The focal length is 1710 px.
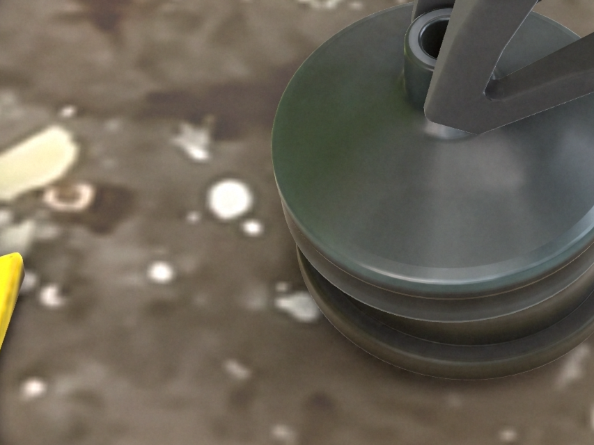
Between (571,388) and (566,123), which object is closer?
(566,123)

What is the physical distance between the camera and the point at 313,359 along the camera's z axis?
1.356 feet

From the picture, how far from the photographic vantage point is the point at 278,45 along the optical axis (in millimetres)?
467

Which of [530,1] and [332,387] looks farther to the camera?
[332,387]

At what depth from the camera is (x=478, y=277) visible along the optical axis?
1.205 feet

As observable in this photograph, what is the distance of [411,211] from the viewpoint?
371 mm

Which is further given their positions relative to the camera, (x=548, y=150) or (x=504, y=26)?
(x=548, y=150)

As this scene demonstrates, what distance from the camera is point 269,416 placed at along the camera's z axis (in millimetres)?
404

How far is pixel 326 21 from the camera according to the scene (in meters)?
0.472

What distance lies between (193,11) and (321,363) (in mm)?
115

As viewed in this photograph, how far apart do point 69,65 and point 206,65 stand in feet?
0.120

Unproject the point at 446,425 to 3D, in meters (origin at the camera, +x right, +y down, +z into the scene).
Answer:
(0.035, 0.048, 0.404)

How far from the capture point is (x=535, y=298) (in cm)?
38.0

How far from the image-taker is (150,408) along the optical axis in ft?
1.327

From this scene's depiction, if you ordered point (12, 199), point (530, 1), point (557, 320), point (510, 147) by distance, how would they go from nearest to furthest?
point (530, 1), point (510, 147), point (557, 320), point (12, 199)

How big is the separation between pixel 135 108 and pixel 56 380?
0.083 meters

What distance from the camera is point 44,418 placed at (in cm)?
40.2

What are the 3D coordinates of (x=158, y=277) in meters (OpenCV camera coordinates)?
(-0.034, 0.014, 0.425)

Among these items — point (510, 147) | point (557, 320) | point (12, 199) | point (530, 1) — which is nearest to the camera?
point (530, 1)

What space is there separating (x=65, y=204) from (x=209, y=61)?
0.195 feet

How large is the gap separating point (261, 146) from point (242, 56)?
3.1cm

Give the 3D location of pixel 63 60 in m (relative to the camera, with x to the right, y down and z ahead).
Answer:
(-0.063, -0.044, 0.462)
